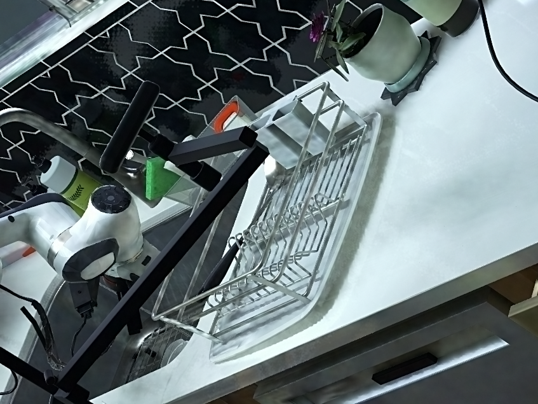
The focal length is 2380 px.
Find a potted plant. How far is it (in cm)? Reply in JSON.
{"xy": [371, 53], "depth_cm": 383.1}
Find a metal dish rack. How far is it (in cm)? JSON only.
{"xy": [267, 252], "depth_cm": 364.7}
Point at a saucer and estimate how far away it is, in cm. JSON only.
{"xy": [395, 89], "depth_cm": 388.7}
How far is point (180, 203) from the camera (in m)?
4.44
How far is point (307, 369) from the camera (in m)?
3.79
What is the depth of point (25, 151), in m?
4.71
